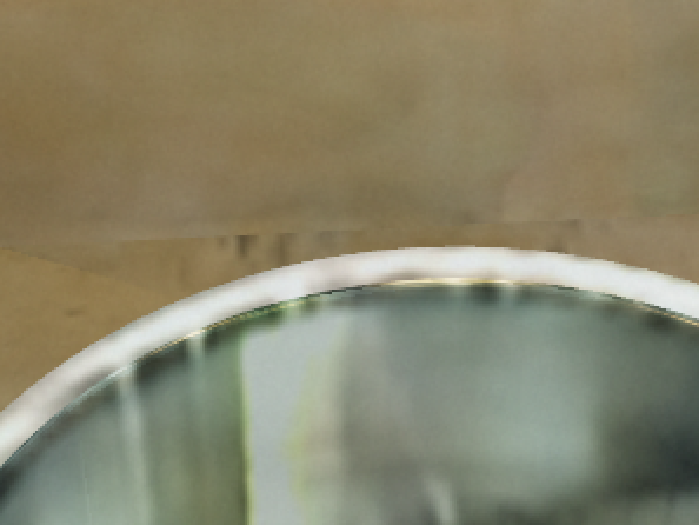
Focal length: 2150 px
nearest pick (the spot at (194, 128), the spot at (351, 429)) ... The spot at (351, 429)
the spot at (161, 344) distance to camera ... 0.34 meters
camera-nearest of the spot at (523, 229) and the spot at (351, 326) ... The spot at (351, 326)
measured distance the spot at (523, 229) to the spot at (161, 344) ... 0.19 meters
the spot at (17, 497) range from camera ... 0.33 meters
